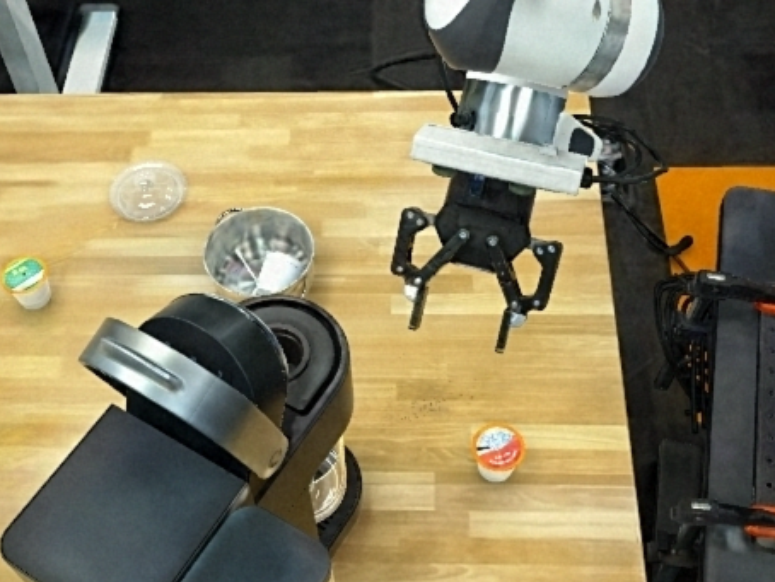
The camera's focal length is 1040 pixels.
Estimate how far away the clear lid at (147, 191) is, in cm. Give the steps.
Actual size: about 9.3 cm
Edge pixels: (109, 191), (186, 191)
Apparent size = 186 - 109 = 77 px
Distance = focal length * actual size / apparent size = 1040 * 9.3 / 77 = 125.6 cm
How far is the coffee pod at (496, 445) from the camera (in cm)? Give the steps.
Actual size: about 5.3 cm
Edge pixels: (489, 425), (508, 476)
Apparent size = sqrt((508 - 489)^2 + (476 - 425)^2) = 54 px
Distance = focal length * actual size / apparent size = 1040 * 5.3 / 54 = 102.1 cm
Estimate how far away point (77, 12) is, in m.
2.547
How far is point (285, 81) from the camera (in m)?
2.389
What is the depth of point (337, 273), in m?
1.174
